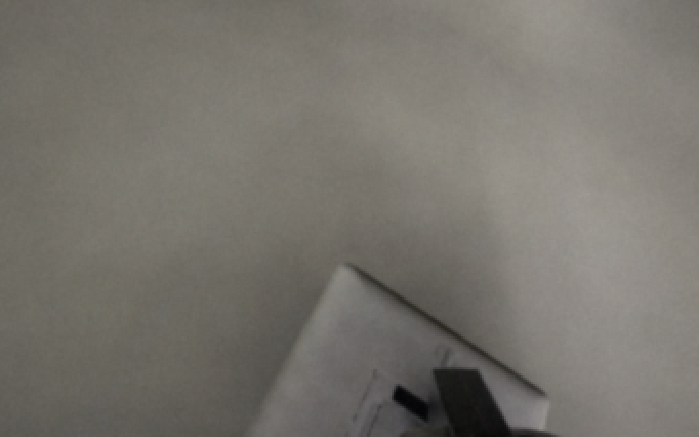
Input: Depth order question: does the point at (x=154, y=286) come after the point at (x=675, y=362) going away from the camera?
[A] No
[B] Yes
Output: A
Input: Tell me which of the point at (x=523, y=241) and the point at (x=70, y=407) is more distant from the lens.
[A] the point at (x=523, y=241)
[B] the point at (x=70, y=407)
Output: A
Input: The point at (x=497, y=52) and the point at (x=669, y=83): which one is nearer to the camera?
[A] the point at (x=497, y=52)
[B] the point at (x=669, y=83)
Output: A
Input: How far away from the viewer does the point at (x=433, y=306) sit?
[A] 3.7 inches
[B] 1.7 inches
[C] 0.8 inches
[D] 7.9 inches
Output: D
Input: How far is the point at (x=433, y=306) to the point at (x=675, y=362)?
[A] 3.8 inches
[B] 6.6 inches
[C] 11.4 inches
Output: A
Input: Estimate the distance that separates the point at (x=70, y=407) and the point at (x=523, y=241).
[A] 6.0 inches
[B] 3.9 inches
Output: A
